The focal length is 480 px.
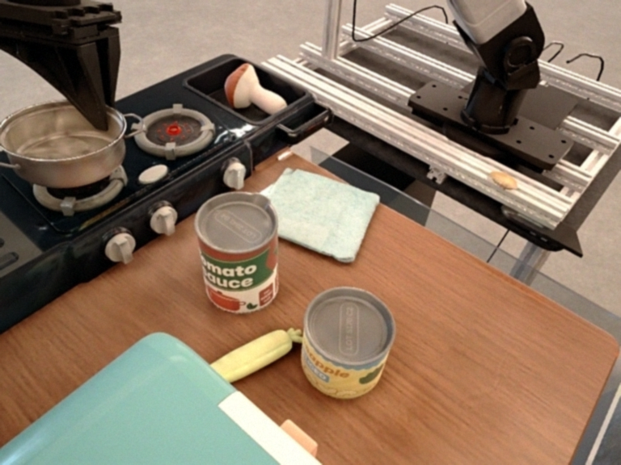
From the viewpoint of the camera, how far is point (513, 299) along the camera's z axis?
0.444 metres

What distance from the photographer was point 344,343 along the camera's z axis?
346 millimetres

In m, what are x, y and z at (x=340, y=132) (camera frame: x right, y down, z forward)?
(0.043, -0.140, 0.675)

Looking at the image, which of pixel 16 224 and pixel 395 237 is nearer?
pixel 16 224

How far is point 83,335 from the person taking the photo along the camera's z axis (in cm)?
39.4

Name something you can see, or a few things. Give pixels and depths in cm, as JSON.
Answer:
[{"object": "silver metal pot", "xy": [65, 157], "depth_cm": 42.2}, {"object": "tomato sauce can", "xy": [237, 262], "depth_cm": 36.5}, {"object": "light blue towel", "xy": [335, 224], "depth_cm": 48.5}]

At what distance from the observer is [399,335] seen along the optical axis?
0.411 metres

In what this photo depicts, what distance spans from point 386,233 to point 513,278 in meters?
0.128

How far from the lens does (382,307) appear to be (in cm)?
36.3

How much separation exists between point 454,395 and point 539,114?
0.435 metres

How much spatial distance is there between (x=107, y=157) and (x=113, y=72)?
0.285 feet

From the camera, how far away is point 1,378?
1.197 feet

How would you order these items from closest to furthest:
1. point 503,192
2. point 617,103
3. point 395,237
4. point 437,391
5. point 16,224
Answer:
point 437,391 < point 16,224 < point 395,237 < point 503,192 < point 617,103

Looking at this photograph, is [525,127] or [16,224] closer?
[16,224]

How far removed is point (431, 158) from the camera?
60.0 cm

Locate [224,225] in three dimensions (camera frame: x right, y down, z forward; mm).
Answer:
(-69, -5, 383)

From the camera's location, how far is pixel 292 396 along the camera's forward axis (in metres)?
0.368
